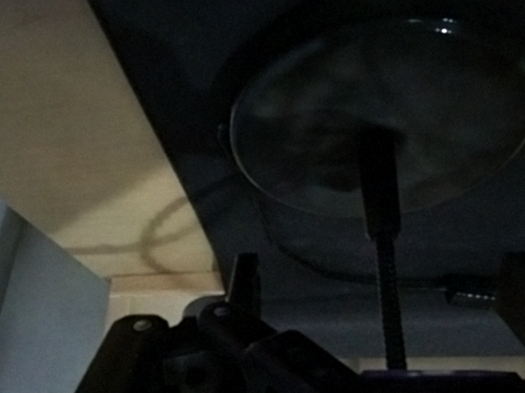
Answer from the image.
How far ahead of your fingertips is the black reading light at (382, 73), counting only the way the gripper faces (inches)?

0.8 inches

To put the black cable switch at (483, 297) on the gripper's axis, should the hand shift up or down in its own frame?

down

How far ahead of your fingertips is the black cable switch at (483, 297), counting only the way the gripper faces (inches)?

5.5 inches

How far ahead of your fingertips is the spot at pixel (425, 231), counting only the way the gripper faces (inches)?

5.4 inches

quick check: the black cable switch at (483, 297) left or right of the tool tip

right

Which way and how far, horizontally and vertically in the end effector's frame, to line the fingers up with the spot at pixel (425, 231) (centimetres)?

right by 6.2 centimetres, down by 3.6 centimetres

